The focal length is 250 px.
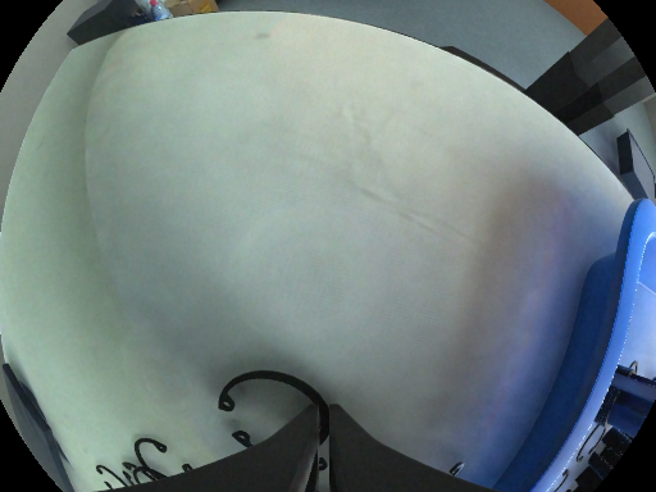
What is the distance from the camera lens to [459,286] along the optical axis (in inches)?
2.69

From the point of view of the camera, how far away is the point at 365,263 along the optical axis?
0.226 feet

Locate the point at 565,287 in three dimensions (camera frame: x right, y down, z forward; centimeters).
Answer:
(9.7, 1.7, 6.8)

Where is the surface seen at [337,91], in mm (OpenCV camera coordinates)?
(3, -51, 72)

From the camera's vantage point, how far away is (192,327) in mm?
68

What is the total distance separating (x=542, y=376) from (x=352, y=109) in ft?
0.417

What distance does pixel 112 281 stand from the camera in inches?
2.72

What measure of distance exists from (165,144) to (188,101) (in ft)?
0.060

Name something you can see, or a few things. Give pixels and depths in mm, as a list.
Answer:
- circlip (258,373): 63 mm

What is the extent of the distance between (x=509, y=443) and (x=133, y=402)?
163mm

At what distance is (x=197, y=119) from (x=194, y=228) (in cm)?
3.9

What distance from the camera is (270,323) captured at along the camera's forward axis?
0.224 ft

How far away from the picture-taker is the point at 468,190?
70mm

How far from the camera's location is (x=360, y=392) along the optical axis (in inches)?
2.64

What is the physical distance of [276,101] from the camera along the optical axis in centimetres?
7.2
